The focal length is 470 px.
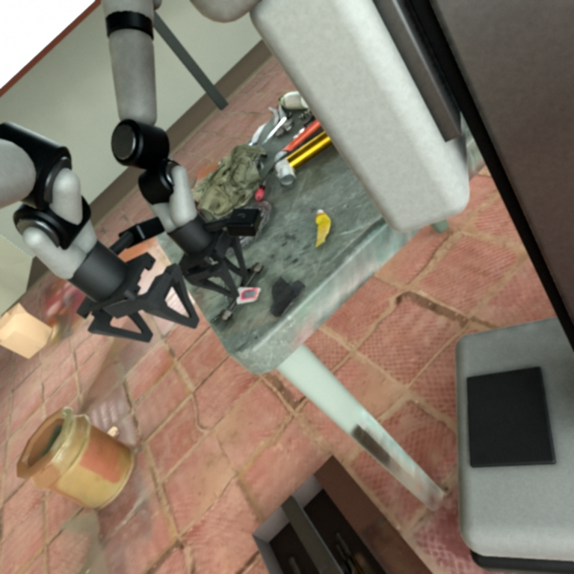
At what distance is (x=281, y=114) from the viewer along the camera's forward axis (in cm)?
130.2

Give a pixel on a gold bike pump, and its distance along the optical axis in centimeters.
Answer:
[312,151], 102.2 centimeters

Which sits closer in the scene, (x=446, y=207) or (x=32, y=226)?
(x=32, y=226)

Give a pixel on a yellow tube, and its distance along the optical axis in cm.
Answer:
(320, 218), 81.8 cm

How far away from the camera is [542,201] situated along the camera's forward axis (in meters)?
0.50

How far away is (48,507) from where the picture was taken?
2.07 meters

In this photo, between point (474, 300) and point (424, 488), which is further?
point (474, 300)

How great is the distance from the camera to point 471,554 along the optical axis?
900 millimetres

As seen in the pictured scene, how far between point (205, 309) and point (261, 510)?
32.00 inches

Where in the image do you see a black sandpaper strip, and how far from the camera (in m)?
[281, 297], 0.734 m

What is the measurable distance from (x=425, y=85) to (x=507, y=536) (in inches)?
29.95

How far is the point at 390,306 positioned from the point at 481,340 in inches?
21.16

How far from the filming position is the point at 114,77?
65.2 centimetres

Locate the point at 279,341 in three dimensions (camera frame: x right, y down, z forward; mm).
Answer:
(-12, 81, 708)

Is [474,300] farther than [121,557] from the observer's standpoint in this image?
No

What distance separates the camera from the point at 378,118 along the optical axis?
16.97 inches

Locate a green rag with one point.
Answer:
(241, 184)

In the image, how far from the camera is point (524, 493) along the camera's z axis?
0.83m

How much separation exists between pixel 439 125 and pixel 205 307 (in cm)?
54.7

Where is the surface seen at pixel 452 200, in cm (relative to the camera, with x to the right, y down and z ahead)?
(16.9, -8.8, 48.3)

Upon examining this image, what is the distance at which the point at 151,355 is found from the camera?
2.38 meters
